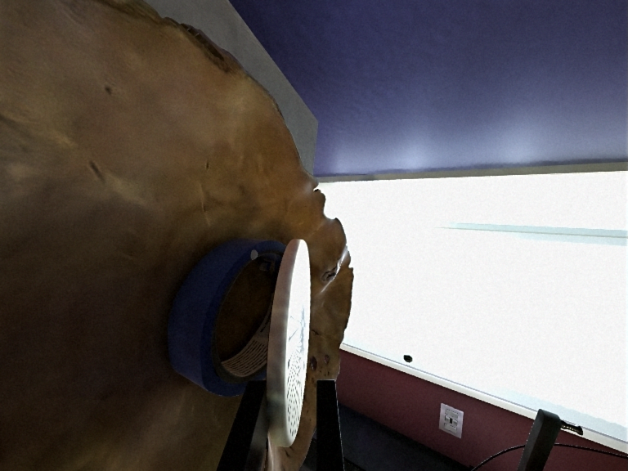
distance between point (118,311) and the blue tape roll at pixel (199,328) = 3.1 cm.
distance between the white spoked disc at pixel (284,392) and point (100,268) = 8.2 cm.
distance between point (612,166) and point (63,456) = 69.1 cm.
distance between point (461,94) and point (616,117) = 19.9 cm.
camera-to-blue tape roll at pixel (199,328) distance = 9.0 cm.
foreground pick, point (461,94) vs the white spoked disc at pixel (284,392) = The white spoked disc at pixel (284,392).
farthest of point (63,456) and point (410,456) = Point (410,456).
